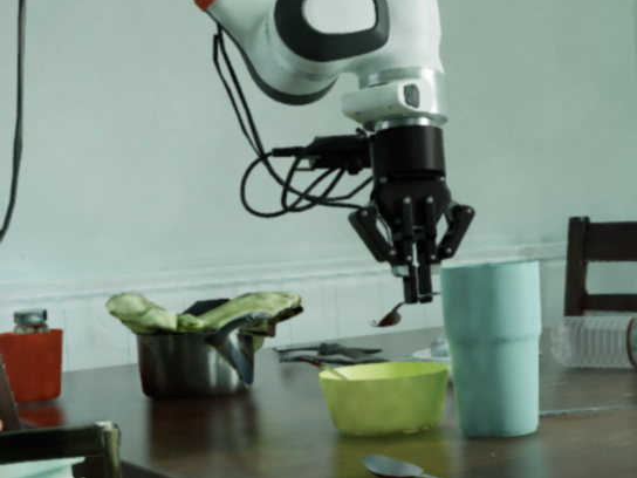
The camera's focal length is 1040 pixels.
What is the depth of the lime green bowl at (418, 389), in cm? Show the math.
Physical size ≈ 10.5 cm
Edge pixels: (326, 403), (446, 394)
Size in the image = √((446 - 326)² + (403 - 394)²) = 120 px
Distance from the camera = focal length × physical size / size in the image = 1040 × 10.5 / 120 = 91.0 cm
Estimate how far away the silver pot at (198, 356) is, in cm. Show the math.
Physical size ≈ 13.6 cm
Edge pixels: (139, 371), (254, 350)
Size in the image = √((254 - 139)² + (371 - 350)²) = 117 px
Distance from the camera = focal length × physical size / size in the image = 1040 × 13.6 / 117 = 120.9 cm
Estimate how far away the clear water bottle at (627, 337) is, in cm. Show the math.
Physical size ≈ 6.0 cm
Edge pixels: (627, 316), (627, 367)
Size in the image = 367 - 316 = 51 px
Distance from the camera = focal length × physical size / size in the image = 1040 × 6.0 / 51 = 122.4 cm
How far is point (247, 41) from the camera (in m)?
1.100
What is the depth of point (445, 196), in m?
1.053
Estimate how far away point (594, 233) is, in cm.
205.0
